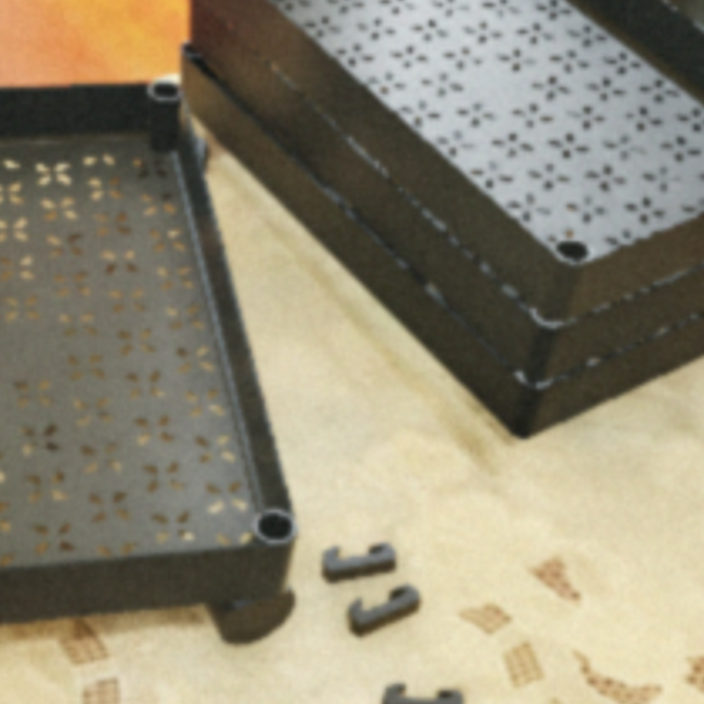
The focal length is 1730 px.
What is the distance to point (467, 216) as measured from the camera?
0.806 m

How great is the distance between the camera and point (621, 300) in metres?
0.801

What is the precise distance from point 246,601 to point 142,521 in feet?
0.194

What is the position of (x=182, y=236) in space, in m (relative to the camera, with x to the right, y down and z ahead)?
(-0.084, -0.057, 0.865)

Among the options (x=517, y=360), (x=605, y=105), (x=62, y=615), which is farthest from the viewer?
(x=605, y=105)

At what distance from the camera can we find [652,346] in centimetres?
84.5

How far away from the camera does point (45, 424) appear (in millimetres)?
761

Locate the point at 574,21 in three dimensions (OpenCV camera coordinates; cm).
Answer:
(12.1, -18.0, 96.4)

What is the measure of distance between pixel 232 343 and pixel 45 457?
103 mm

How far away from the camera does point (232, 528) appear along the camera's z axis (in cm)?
72.9

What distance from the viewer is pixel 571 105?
35.65 inches

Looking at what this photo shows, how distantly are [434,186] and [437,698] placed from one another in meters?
0.249

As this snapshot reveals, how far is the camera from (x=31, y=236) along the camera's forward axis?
0.852 meters

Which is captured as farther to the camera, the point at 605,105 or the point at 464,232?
the point at 605,105

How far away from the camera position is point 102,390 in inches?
30.72

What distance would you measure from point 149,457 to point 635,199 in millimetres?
274

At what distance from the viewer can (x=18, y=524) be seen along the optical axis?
717mm

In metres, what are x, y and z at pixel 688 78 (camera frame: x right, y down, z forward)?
(0.176, -0.143, 0.926)

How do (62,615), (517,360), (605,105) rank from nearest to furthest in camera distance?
1. (62,615)
2. (517,360)
3. (605,105)

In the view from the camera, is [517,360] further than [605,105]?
No

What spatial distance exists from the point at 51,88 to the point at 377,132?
0.172m

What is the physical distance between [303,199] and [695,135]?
20.4cm
